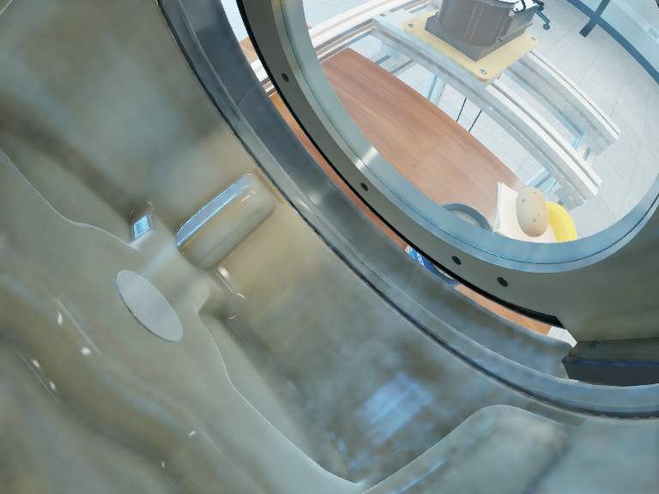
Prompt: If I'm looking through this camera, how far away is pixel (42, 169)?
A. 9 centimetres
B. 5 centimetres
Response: A. 9 centimetres

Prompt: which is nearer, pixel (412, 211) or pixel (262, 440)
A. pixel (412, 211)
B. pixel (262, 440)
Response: B. pixel (262, 440)

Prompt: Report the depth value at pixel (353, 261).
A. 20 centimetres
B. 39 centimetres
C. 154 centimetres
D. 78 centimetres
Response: A. 20 centimetres

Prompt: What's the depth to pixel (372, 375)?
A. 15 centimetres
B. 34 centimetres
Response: A. 15 centimetres

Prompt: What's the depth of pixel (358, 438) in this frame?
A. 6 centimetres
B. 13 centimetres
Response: B. 13 centimetres

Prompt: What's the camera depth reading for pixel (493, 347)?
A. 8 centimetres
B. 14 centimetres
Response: B. 14 centimetres

